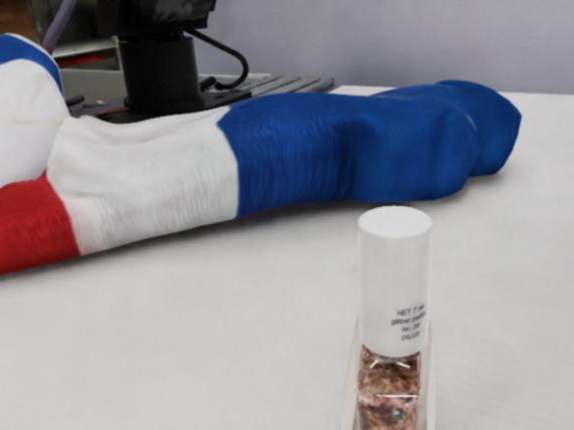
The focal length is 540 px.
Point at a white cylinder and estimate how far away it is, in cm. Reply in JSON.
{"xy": [384, 272], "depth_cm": 11.1}
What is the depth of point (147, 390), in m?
0.166
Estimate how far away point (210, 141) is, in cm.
24.5
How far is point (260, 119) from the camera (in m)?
0.249
